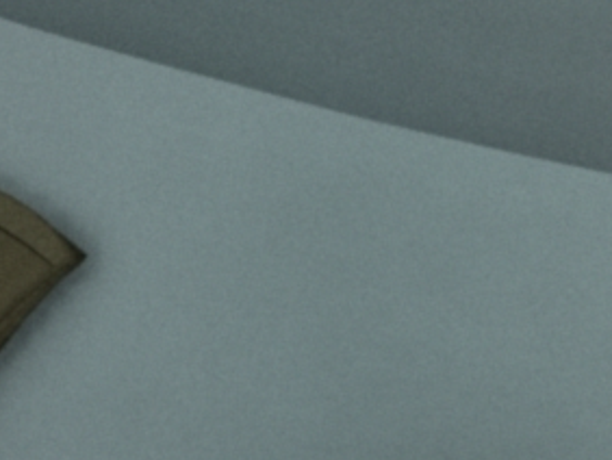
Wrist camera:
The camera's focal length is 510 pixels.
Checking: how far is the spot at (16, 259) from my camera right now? 20.9 cm
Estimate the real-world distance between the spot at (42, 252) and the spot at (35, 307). 2.0 cm
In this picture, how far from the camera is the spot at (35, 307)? 20.6 cm
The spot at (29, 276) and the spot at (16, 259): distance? 0.9 cm
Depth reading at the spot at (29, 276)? 20.4 cm
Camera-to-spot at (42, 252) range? 20.9 cm
